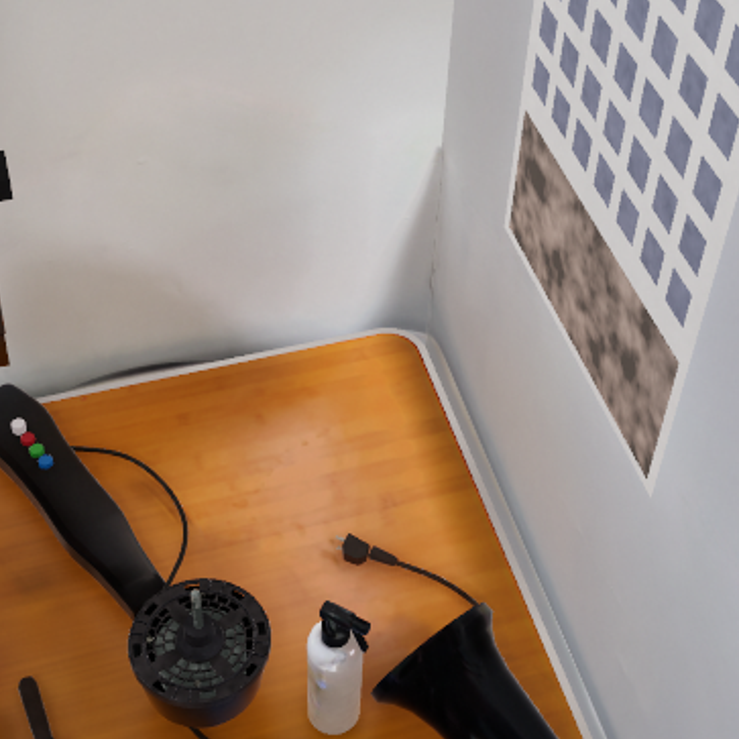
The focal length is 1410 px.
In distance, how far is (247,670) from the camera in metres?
1.330

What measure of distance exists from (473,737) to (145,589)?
1.156ft

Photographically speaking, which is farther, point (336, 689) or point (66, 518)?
point (66, 518)

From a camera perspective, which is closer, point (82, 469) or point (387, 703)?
point (387, 703)

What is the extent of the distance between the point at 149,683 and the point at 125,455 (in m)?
0.315

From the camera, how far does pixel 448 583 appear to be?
143.4cm

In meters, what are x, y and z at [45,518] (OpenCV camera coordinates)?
(-0.328, 0.150, 1.457)

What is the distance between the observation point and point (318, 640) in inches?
48.91

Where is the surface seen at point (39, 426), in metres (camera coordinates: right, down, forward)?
(-0.348, 0.060, 1.511)

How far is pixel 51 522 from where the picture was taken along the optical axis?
4.723 feet

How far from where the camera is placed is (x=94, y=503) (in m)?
1.447

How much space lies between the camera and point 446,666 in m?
1.259

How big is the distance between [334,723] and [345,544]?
0.663 ft

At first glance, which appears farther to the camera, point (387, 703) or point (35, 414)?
point (35, 414)

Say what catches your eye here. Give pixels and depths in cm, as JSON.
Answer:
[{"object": "black fan motor assembly", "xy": [202, 668], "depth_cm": 128.1}, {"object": "white spray bottle", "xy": [332, 715], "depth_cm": 130.1}]

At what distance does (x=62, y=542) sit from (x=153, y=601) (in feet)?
0.555

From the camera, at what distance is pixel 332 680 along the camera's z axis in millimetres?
1254

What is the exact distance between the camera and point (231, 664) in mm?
1277
